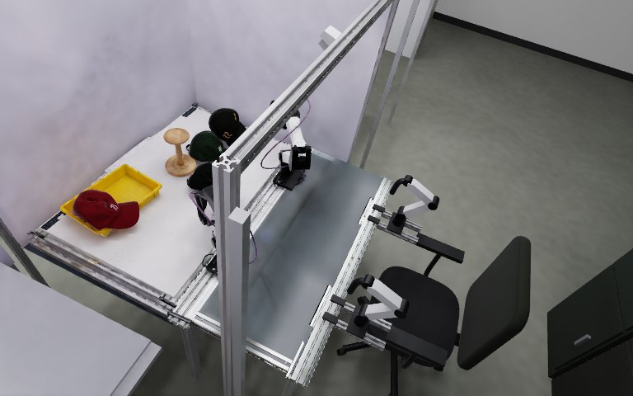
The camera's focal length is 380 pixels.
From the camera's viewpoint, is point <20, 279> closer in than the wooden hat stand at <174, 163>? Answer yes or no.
yes
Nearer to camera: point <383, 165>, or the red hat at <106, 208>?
red hat at <106, 208>
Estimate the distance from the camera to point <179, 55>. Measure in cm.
210
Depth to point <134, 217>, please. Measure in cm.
172
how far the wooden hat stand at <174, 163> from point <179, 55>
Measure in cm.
61
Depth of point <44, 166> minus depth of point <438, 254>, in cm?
-43
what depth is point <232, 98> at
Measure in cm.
231
